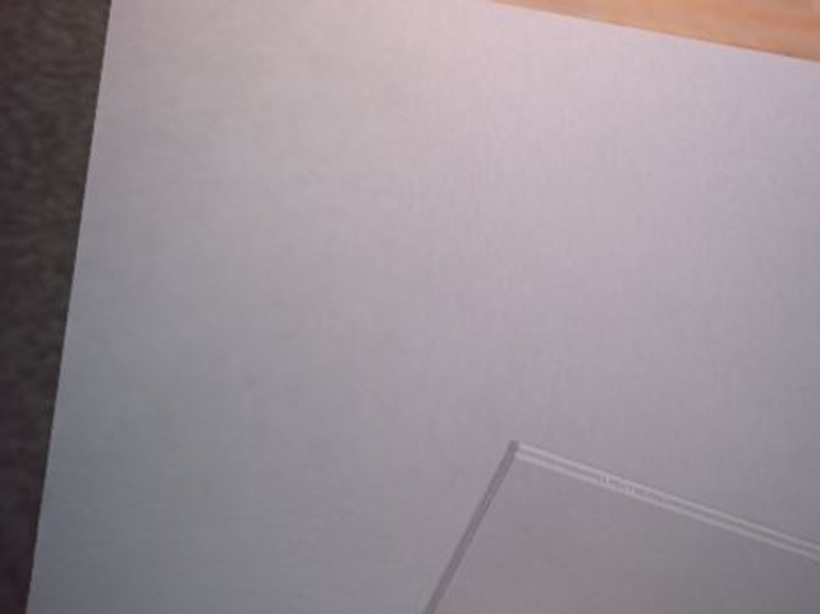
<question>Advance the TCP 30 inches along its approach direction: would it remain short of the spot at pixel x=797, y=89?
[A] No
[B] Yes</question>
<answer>A</answer>
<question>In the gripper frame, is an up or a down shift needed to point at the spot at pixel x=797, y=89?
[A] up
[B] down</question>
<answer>B</answer>
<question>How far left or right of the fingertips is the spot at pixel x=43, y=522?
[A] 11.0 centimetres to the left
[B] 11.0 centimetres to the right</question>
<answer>A</answer>
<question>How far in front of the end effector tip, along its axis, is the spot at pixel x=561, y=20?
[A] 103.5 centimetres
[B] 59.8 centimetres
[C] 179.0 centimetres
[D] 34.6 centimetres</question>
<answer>D</answer>
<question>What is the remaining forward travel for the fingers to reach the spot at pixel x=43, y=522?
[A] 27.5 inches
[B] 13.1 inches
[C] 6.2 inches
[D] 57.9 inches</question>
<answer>C</answer>
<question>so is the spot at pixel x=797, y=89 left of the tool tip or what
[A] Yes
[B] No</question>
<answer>B</answer>
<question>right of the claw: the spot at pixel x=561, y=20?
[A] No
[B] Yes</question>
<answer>B</answer>
